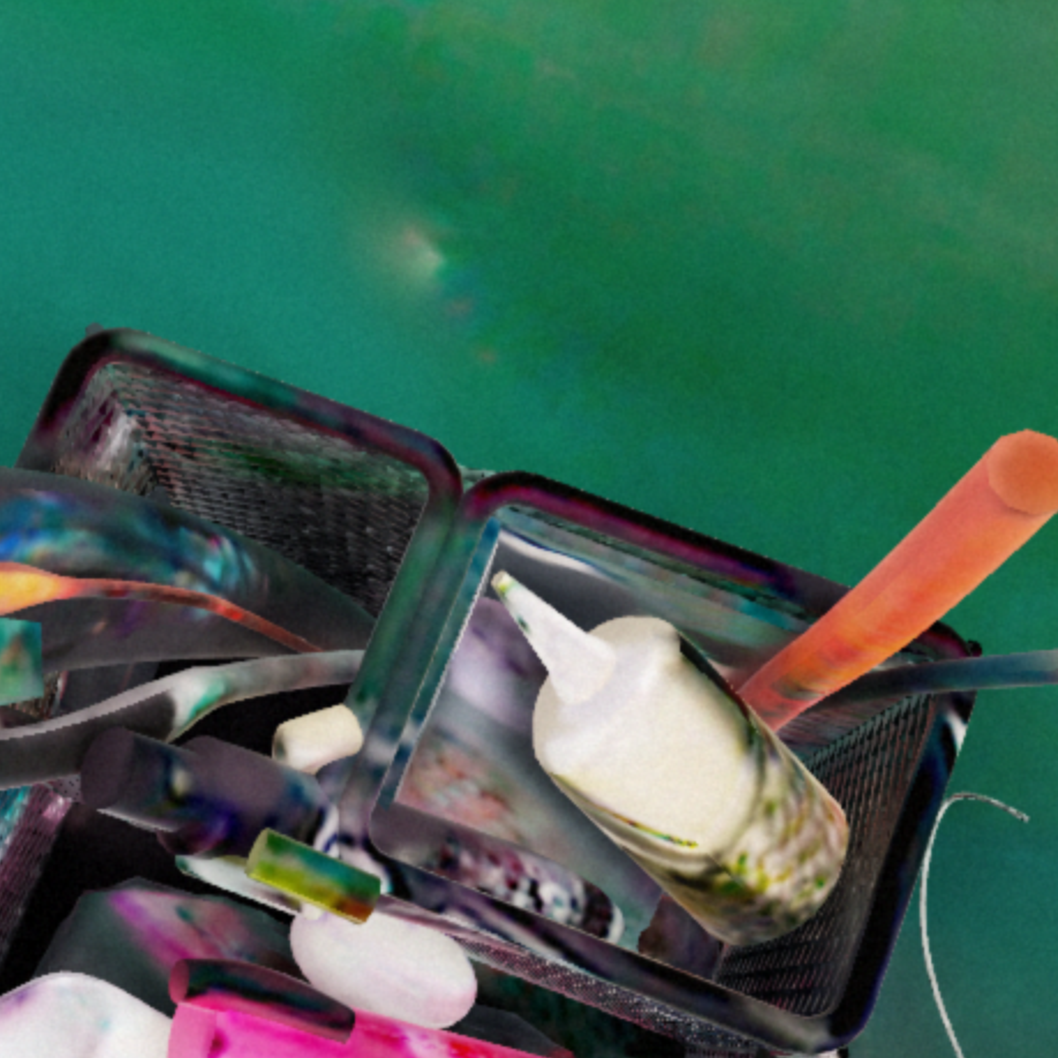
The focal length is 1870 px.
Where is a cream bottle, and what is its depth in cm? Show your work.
Position in the image: (729, 858)
Edges: (491, 581), (818, 908)
Size in the image = √((818 − 491)² + (908 − 581)²) = 462 px
True size ≈ 5.2 cm
Distance = focal length × true size ÷ size in the image = 1870 × 5.2 ÷ 462 = 21.0 cm
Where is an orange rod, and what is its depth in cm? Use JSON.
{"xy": [920, 598], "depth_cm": 16.1}
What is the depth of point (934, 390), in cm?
29.7
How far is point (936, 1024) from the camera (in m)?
0.274
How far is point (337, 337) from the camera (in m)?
0.302
